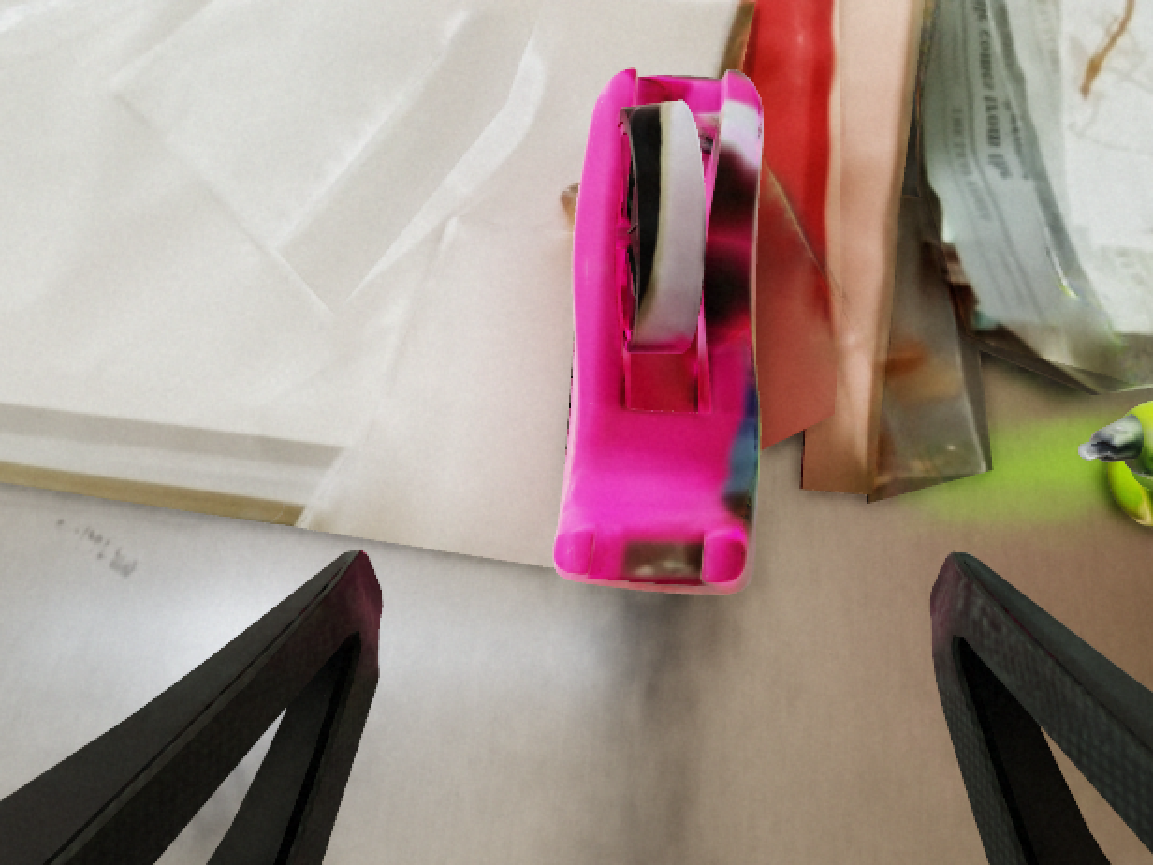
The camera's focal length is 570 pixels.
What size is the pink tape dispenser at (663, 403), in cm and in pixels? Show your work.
Physical size ≈ 19.2 cm
Edges: (651, 591), (685, 75)
Size in pixels = √((685 − 651)² + (591 − 75)²) = 517 px
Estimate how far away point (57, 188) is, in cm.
30.3
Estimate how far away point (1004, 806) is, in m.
0.08
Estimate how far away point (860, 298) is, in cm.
29.3
